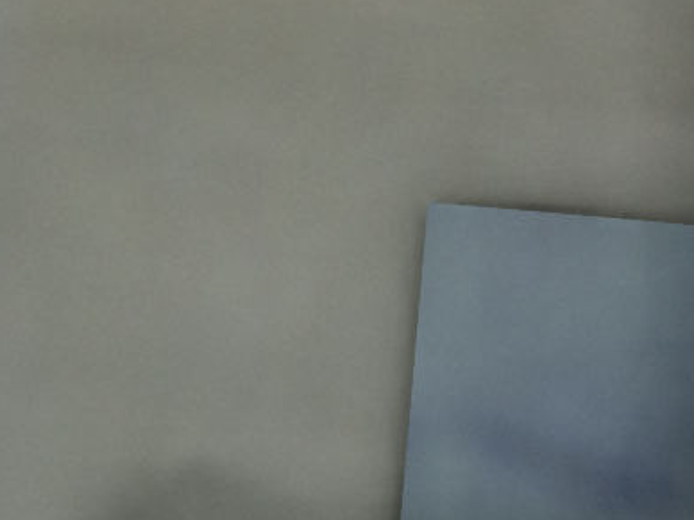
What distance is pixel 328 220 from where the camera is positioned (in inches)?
6.36

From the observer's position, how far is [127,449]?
6.45 inches

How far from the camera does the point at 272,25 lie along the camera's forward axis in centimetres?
16.2

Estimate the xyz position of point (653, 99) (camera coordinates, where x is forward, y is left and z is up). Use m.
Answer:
(0.158, -0.034, 0.018)

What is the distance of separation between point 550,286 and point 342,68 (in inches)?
1.30

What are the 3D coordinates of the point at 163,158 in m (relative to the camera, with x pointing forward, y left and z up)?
(0.163, 0.020, 0.011)

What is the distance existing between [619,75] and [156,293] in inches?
2.21

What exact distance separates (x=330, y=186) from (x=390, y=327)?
0.017 meters

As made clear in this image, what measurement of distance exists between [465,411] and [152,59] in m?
0.052

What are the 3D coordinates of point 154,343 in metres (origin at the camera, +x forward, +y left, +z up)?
(0.163, 0.021, -0.009)

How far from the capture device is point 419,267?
6.33 inches

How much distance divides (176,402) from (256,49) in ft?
0.131

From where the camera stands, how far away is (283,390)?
0.532 ft

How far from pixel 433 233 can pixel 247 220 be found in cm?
2.1

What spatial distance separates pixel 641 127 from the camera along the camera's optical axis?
158mm

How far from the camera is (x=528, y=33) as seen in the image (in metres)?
0.159

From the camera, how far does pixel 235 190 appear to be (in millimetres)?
162

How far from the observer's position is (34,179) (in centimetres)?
16.4
